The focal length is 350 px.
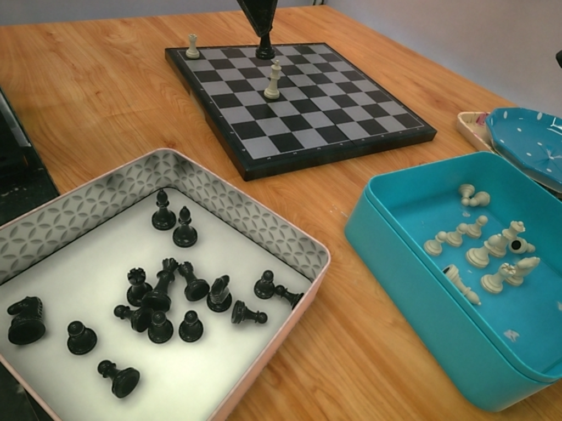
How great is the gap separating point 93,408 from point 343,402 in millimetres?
150

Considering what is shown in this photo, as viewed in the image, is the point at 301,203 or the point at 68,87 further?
the point at 68,87

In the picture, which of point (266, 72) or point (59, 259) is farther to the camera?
point (266, 72)

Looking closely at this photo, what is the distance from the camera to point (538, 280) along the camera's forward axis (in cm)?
32.9

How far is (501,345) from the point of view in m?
0.21

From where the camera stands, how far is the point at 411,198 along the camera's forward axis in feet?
1.21

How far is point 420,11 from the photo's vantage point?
733mm

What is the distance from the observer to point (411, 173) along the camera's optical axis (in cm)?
32.6

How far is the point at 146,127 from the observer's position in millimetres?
391

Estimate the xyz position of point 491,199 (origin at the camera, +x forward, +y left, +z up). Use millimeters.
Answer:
(383, -230, 12)

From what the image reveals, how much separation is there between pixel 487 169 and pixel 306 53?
341 mm

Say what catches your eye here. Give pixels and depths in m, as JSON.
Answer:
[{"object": "black pawn", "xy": [125, 378], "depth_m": 0.195}, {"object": "black queen", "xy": [154, 296], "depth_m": 0.228}]

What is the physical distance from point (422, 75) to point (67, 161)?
0.59 m

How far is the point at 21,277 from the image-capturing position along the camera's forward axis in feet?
0.79

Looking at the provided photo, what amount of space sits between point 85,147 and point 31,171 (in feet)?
0.18

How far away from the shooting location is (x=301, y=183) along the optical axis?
14.65 inches

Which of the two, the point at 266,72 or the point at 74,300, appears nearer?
the point at 74,300

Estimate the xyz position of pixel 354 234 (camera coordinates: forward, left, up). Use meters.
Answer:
(0.313, -0.066, -0.021)
